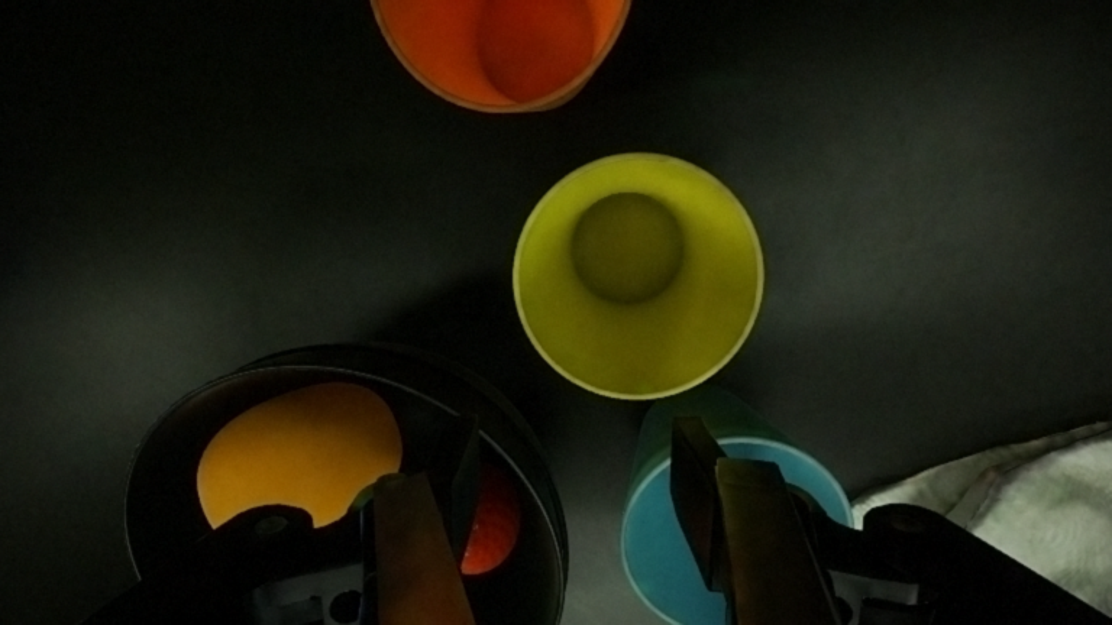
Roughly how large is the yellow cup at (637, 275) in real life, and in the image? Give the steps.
Physical size ≈ 7.8 cm
Opposite edges: (549, 364), (726, 187)
Apparent size = √((726 - 549)² + (364 - 187)²) = 250 px
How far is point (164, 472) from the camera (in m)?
0.220
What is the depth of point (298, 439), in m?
0.194
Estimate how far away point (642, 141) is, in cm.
24.3
